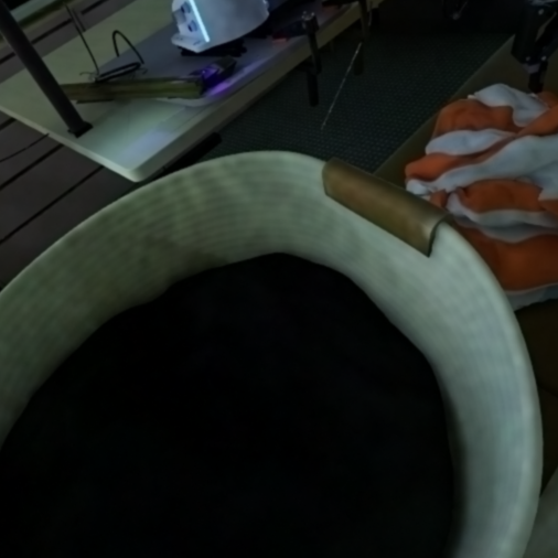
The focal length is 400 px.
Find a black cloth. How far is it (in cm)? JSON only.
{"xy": [188, 518], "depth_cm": 22.8}
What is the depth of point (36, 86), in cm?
113.9
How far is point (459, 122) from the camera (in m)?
0.71
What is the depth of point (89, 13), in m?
1.59
